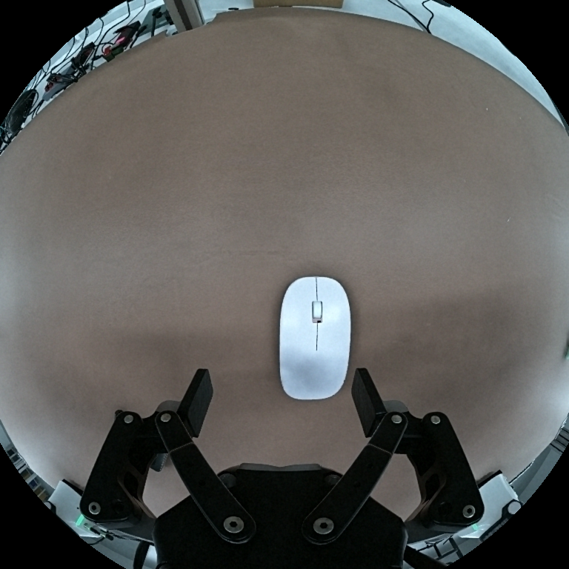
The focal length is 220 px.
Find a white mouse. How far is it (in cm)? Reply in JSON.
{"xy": [306, 301], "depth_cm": 18.0}
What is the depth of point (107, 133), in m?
0.185
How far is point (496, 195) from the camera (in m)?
0.191
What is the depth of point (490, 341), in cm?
20.4
